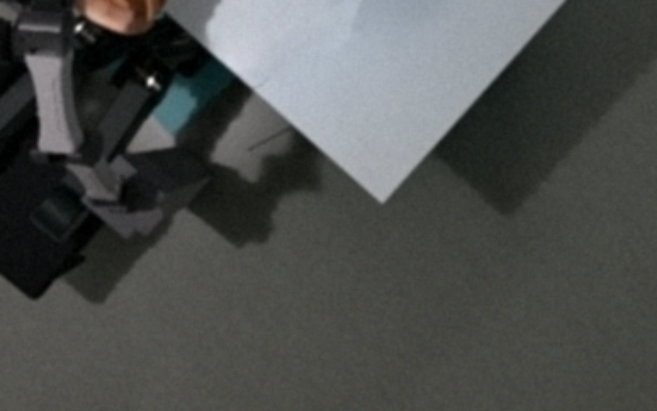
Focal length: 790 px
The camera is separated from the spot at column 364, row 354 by 2.57 meters.
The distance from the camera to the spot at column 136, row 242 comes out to 2.55 meters.
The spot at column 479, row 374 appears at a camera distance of 2.57 meters.
